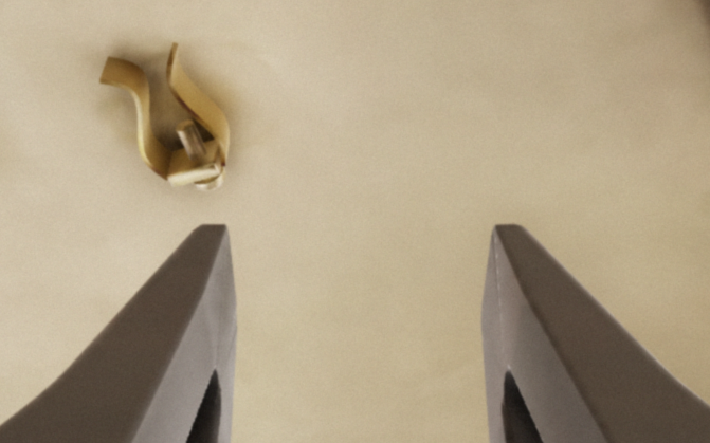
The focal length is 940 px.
The estimated distance from the brass contact clip near (183, 165) to pixel (358, 127) is 2.5 cm.
From pixel (563, 126) to pixel (106, 354) it is 8.5 cm.
In camera coordinates, the brass contact clip near (183, 165) has a depth of 13.4 cm.
Between pixel (106, 354) and pixel (60, 252), the one that comes first in depth is pixel (106, 354).
Seen from the camera, of pixel (358, 127) and pixel (19, 424) the further one is pixel (358, 127).
